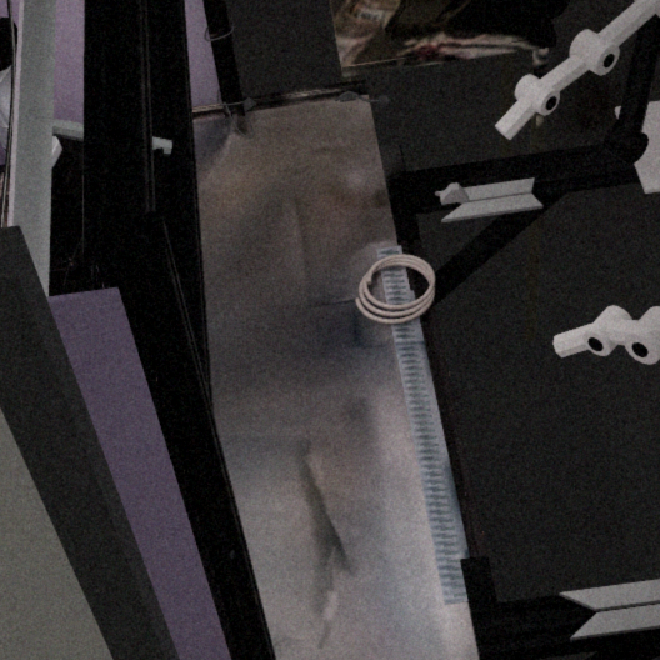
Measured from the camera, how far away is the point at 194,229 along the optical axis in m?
0.908

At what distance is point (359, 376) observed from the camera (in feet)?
5.776

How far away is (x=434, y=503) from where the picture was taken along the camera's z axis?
162.5 centimetres

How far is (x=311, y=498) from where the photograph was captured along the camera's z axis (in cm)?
164.6

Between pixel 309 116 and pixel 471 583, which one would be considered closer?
pixel 471 583

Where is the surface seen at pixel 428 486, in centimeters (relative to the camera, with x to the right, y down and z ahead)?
(11.7, 18.6, 164.1)

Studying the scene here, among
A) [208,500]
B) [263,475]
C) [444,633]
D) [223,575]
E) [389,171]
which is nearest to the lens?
[208,500]

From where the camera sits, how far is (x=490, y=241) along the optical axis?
6.707ft

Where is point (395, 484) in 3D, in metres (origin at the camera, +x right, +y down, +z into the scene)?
(0.078, 0.184, 1.648)

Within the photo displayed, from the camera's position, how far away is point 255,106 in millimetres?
2115

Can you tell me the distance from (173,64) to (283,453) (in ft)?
2.483

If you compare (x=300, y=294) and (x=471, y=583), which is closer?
(x=471, y=583)

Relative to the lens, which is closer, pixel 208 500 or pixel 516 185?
pixel 208 500

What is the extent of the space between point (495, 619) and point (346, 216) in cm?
67.0

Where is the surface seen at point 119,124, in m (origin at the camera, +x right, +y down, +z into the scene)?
(-0.105, -0.103, 0.694)

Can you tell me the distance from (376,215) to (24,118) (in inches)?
41.35

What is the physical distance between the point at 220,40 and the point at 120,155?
1379 millimetres

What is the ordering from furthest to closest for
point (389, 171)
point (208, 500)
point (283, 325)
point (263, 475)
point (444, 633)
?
1. point (389, 171)
2. point (283, 325)
3. point (263, 475)
4. point (444, 633)
5. point (208, 500)

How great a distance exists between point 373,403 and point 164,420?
40.91 inches

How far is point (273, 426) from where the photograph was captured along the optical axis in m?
1.721

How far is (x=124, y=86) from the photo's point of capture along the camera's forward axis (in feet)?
2.293

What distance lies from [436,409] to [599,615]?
1.135 ft

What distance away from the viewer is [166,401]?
70.5 cm
